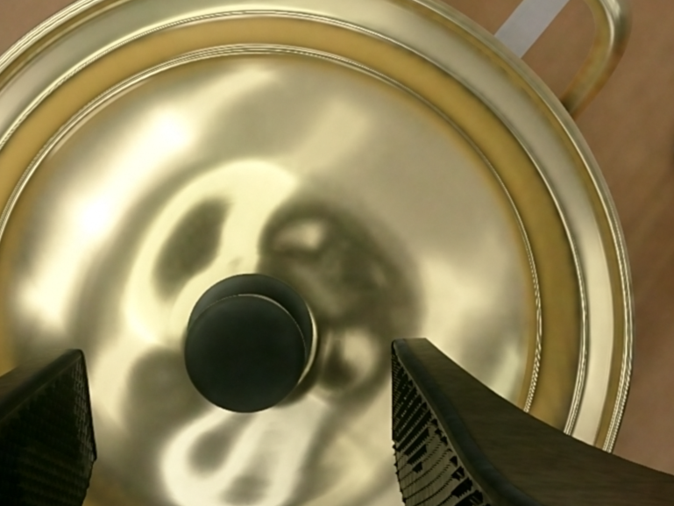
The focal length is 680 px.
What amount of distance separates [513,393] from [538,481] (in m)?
0.10

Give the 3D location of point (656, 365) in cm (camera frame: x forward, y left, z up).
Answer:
(23.4, -10.7, -3.8)

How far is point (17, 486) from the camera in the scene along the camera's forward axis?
9.1 cm

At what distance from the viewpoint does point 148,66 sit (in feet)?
0.52

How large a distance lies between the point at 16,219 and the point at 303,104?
0.07 m

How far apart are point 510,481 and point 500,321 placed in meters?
0.10

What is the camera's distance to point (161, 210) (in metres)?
0.15

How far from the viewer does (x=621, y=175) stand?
0.23 metres

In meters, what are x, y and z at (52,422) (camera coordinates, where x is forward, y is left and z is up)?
(0.101, 0.043, -0.025)

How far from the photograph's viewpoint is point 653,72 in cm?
23.0

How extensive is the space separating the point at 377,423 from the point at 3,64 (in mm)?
115

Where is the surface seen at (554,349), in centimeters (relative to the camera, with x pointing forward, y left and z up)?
(16.0, -5.0, -2.2)

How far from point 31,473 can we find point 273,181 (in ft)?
0.26

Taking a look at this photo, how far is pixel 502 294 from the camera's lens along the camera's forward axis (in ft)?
0.52

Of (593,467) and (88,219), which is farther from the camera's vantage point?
(88,219)

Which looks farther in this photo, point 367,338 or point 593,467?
point 367,338

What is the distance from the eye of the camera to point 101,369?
6.01 inches

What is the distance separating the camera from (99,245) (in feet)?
0.50

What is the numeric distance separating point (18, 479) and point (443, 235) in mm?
99

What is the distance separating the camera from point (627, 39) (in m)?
0.14
